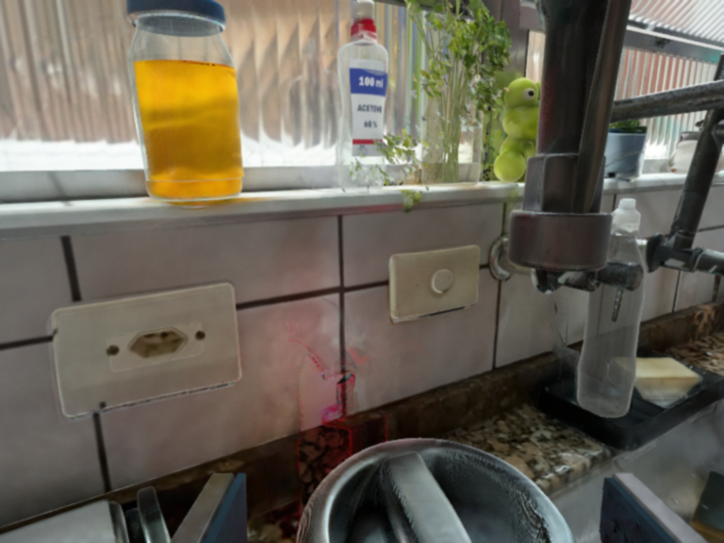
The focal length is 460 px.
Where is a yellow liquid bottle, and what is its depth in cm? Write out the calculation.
Location: (166, 73)
Edges: (176, 16), (195, 200)
Size in the image = √((195 - 176)² + (200 - 16)²) = 185 px
True size ≈ 11.9 cm
Depth = focal length × true size / size in the image = 460 × 11.9 / 185 = 29.6 cm
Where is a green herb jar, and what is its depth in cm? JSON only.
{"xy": [455, 137], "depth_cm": 44.4}
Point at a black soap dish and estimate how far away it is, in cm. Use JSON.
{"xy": [646, 424], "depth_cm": 48.0}
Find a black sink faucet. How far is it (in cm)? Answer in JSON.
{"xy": [570, 224], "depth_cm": 21.5}
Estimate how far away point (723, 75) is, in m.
0.468
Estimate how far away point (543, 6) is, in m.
0.218
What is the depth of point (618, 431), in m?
0.474
